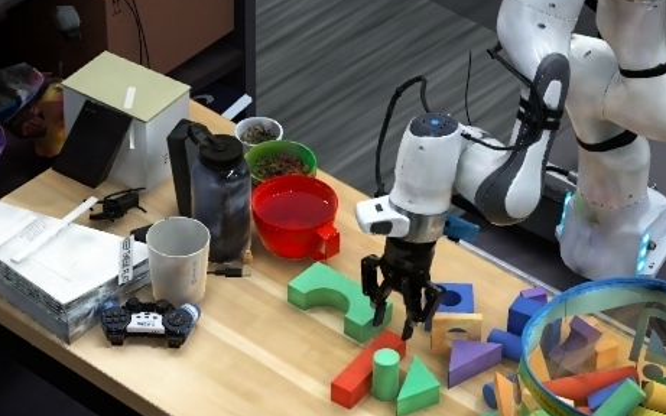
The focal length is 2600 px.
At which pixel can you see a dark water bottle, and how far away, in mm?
(228, 237), 4072 mm

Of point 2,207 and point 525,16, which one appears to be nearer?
point 525,16

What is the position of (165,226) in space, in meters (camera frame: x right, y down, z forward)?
(-0.259, 0.028, 4.020)

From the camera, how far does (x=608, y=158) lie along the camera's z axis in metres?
4.047

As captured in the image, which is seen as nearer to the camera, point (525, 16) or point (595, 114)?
point (525, 16)

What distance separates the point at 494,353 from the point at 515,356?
0.102ft

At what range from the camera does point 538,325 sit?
3604mm

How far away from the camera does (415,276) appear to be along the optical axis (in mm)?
3833

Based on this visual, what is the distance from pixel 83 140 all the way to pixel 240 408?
60.4cm

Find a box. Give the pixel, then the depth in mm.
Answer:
[156, 94], 4210 mm

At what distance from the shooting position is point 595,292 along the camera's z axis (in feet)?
11.967

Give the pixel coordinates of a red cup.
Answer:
[305, 217]

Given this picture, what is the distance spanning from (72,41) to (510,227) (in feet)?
3.250

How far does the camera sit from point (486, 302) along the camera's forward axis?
4.058 m

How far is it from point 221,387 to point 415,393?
0.293 meters

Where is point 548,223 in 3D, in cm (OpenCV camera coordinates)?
(35.6, 2.5, 431.2)

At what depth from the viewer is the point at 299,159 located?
427.3 cm

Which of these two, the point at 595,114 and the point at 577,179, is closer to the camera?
the point at 595,114

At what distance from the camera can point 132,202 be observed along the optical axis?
4210mm

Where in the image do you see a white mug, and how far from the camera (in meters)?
(181,253), 4.055 meters

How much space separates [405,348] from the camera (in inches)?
155.23
